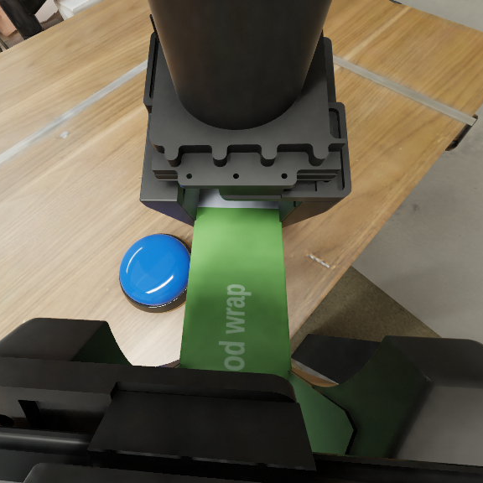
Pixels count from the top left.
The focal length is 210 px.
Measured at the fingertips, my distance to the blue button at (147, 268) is 11.6 centimetres.
